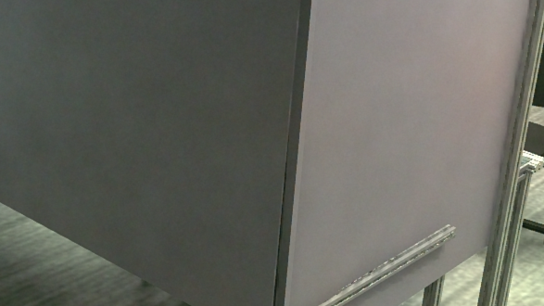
[request] I'd like the distance from the camera to the point at 290,61.
[reply] 6.3 ft.
[request] How far is the point at 96,53 from where the picture was taken?
[reply] 7.5 ft.
[request] Could you check which is nearer to the camera, the point at 1,150 or the point at 243,64?
[reply] The point at 243,64.
[request] Which is the closer of the two, the point at 183,38 or the point at 424,149?
[reply] The point at 183,38.
